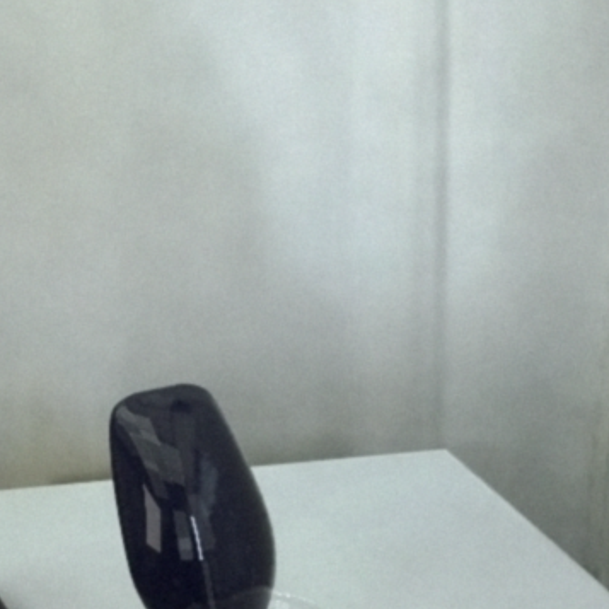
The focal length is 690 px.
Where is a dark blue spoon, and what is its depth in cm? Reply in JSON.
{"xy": [179, 468], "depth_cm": 21.6}
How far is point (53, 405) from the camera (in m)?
0.885
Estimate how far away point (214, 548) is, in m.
0.211
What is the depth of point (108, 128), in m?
0.809
